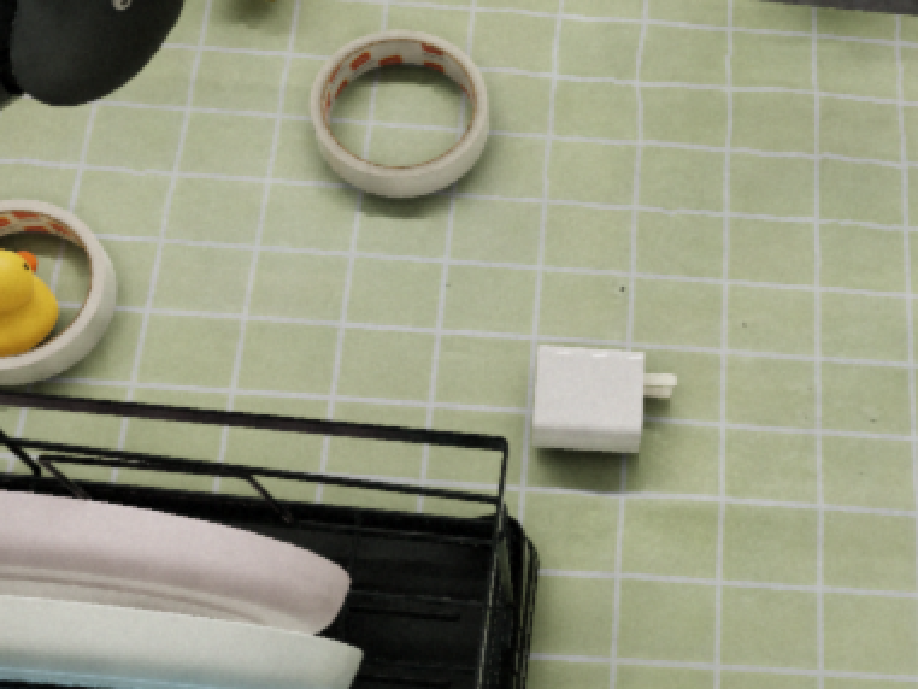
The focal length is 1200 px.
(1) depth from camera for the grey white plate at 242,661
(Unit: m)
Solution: 0.373
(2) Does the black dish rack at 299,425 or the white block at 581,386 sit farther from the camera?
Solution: white block
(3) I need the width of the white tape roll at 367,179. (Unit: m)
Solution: 0.090
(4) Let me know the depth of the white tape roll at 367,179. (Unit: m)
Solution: 0.606
